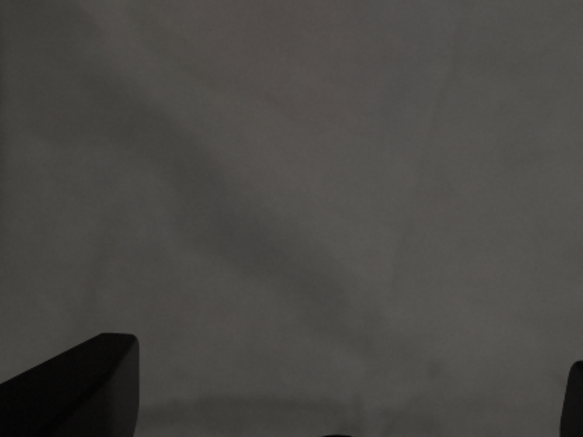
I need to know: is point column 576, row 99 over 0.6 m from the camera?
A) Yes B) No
B
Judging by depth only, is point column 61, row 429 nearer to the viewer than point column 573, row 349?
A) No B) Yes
B
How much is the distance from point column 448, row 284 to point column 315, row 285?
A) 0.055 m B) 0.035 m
B
